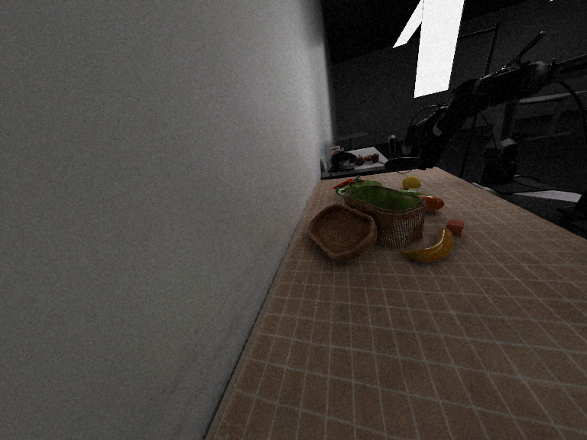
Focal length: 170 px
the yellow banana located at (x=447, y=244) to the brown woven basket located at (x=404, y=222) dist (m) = 0.115
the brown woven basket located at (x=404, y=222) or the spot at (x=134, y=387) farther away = brown woven basket located at (x=404, y=222)
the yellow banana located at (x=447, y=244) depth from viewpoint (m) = 0.455
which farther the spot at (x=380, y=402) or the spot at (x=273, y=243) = spot at (x=273, y=243)
